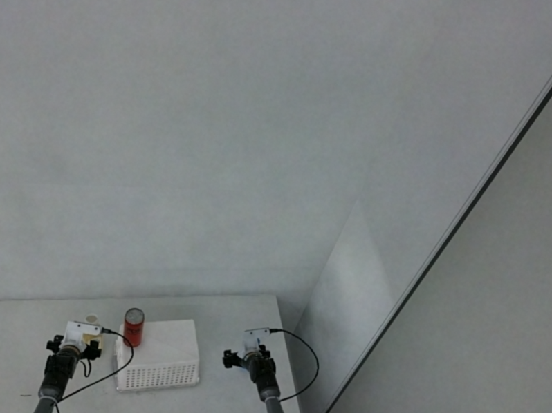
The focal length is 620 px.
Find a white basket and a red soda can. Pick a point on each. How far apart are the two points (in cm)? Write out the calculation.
White basket: at (160, 336), depth: about 193.3 cm
Red soda can: at (130, 322), depth: about 177.6 cm
Offset across the image: about 8.0 cm
Depth offset = 193.3 - 177.6 = 15.7 cm
Straight-line distance = sqrt(offset across the image^2 + depth offset^2) = sqrt(8.0^2 + 15.7^2) = 17.6 cm
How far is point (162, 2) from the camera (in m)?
1.303
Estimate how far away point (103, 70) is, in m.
1.408
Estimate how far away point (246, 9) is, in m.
1.353
